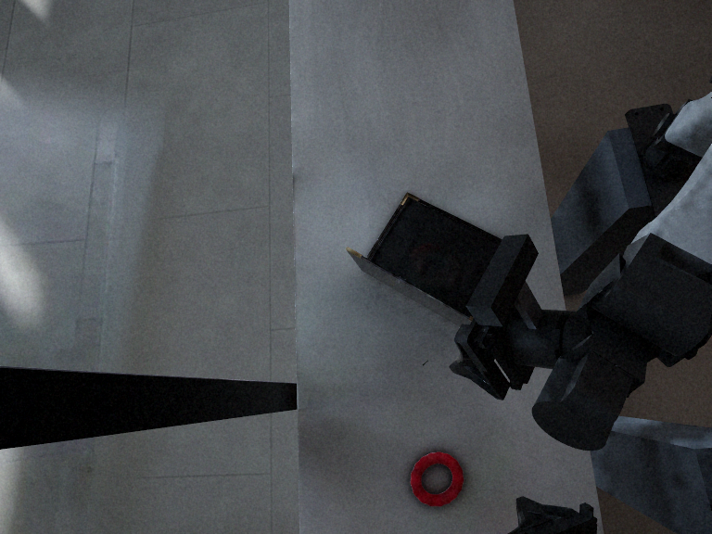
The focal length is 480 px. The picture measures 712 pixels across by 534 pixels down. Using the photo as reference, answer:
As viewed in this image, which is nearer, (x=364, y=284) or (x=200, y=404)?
(x=200, y=404)

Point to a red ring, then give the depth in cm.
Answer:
(436,456), 73.1 cm

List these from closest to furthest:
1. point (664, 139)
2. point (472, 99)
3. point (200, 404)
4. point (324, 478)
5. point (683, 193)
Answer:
point (683, 193) < point (200, 404) < point (664, 139) < point (324, 478) < point (472, 99)

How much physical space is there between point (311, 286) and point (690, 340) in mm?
602

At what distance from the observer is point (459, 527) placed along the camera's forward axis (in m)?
0.717

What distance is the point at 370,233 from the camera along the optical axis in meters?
0.858

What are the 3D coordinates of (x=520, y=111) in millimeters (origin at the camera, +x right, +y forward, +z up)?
(298, 869, 282)

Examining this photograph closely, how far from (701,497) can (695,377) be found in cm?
86.3

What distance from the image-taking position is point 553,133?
162.6 centimetres

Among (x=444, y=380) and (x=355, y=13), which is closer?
(x=444, y=380)

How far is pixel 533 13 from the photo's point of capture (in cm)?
175.5

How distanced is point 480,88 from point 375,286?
42.2cm

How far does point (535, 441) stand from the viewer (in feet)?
2.393

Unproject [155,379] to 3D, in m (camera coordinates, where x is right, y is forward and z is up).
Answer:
(-0.181, 0.433, -0.102)

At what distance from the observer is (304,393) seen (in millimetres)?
805

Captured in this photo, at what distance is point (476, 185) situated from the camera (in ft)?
2.780

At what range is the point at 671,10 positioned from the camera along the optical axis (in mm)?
1668

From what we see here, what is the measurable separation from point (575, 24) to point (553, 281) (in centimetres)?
136.9
